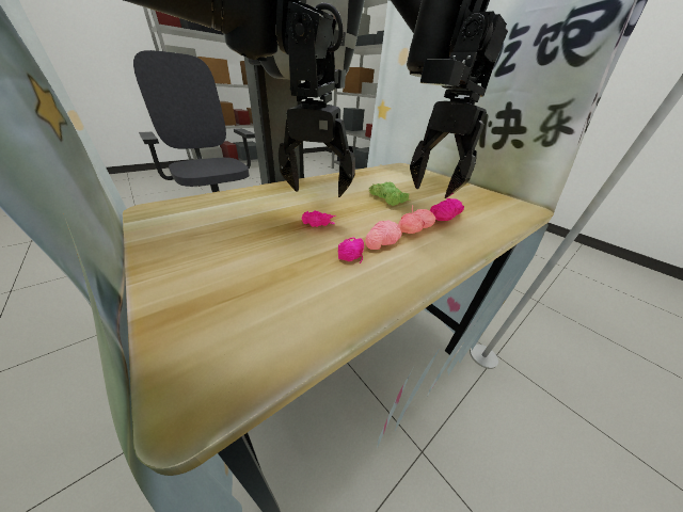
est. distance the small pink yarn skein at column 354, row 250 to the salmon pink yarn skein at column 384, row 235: 0.07m
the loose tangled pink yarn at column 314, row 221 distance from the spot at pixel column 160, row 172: 1.59m
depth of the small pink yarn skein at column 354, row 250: 0.41m
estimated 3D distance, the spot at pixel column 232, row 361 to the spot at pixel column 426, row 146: 0.51m
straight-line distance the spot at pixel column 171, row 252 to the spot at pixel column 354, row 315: 0.35m
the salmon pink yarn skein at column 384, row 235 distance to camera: 0.44m
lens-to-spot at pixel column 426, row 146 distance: 0.48m
